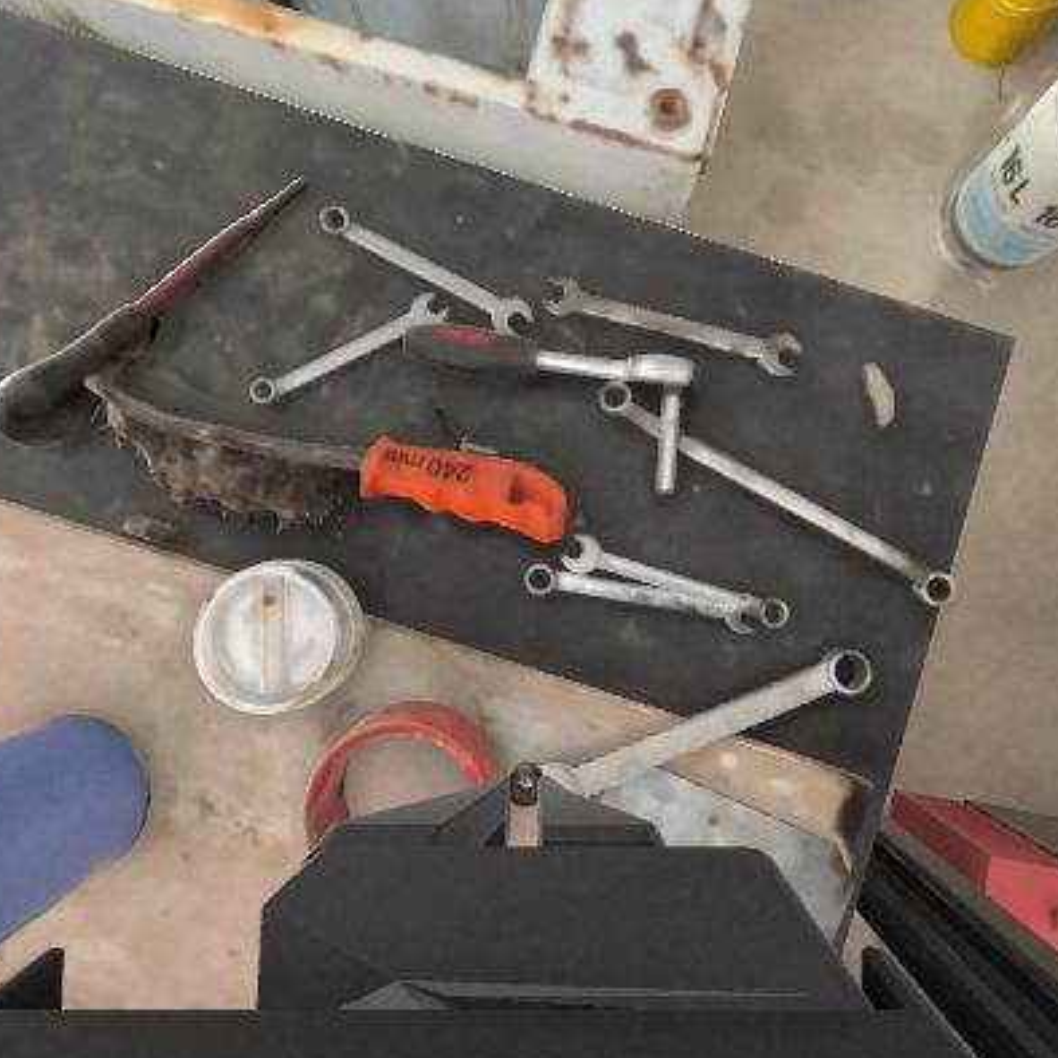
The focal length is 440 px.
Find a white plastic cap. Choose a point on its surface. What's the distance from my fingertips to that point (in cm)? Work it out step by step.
Where the fingertips would meet: pixel (526, 796), depth ≈ 13.8 cm
White plastic cap: pixel (288, 645), depth ≈ 19.7 cm
Ahead = object depth − fingertip depth = 19.7 − 13.8 = 5.9 cm
Right of the fingertips ≈ -11.2 cm
Down from the fingertips ≈ -3.2 cm
Total distance = √(ahead² + right² + down²) = √(5.9² + (-11.2)² + (-3.2)²) = 13.1 cm
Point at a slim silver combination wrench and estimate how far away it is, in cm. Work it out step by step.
Location: (353, 232)
Edge pixels: (320, 217), (512, 316)
Size in the image = √((512 − 320)² + (316 − 217)²) = 216 px
Actual size ≈ 11.2 cm
Distance from the camera = focal length × actual size / size in the image = 440 × 11.2 / 216 = 22.8 cm
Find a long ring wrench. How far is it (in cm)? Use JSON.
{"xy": [809, 516], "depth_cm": 22.1}
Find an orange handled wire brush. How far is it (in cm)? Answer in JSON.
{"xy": [221, 457], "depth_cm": 20.6}
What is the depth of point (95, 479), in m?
0.224
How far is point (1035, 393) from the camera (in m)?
1.052
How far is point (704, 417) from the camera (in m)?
0.228
